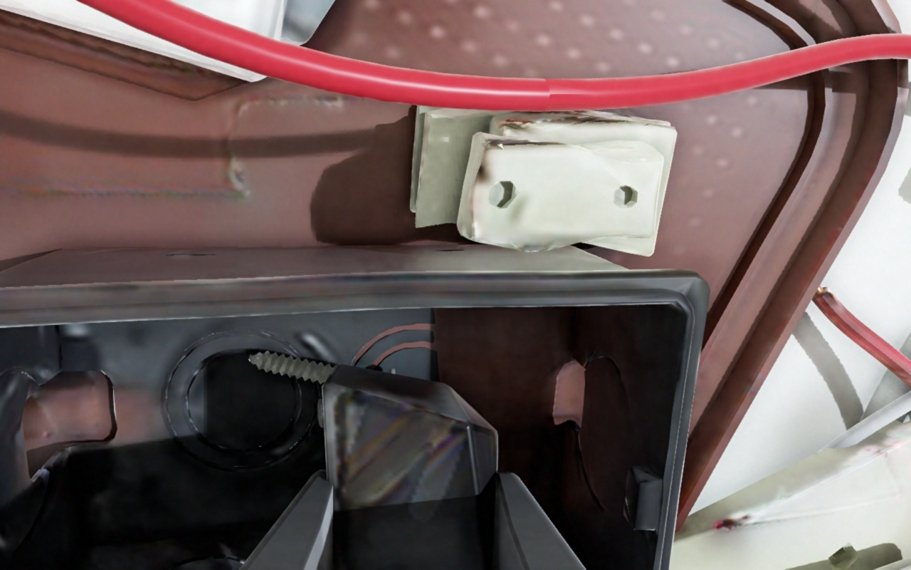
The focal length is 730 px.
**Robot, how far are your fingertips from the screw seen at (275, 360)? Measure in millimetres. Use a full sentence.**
The screw seen at (275, 360) sits 34 millimeters from the gripper's fingertips.

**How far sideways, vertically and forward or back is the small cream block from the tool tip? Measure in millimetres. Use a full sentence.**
Seen from the gripper's frame, the fingertips reach the small cream block by moving 14 millimeters right, 51 millimeters up and 9 millimeters forward.

